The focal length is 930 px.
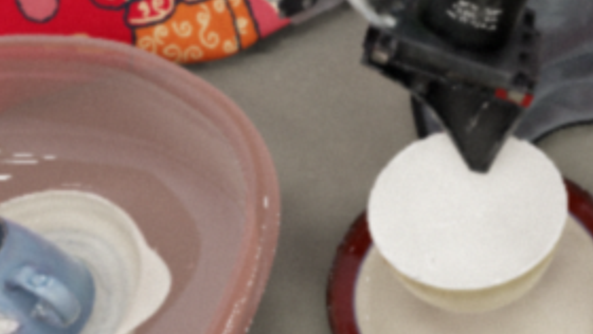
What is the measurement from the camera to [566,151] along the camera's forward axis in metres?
0.688

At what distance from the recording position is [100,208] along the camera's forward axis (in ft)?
2.406

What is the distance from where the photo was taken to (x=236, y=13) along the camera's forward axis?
0.819 m

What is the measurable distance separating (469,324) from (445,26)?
0.213 m

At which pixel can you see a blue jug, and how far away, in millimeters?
(3, 322), 643 millimeters

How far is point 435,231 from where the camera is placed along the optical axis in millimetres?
605

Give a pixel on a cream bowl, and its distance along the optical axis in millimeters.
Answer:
(494, 250), 588 millimeters

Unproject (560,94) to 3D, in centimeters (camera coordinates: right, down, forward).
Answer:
(20.7, -5.7, 71.5)

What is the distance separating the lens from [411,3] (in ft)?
1.729

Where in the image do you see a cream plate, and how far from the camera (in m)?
[130, 292], 0.692 m

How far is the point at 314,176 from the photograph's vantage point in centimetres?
73.5

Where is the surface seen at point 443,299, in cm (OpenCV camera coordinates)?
(8.4, 7.5, 52.5)

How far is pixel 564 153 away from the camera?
0.688 meters

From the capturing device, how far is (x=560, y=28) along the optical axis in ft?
2.515

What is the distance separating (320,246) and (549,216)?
0.190 meters
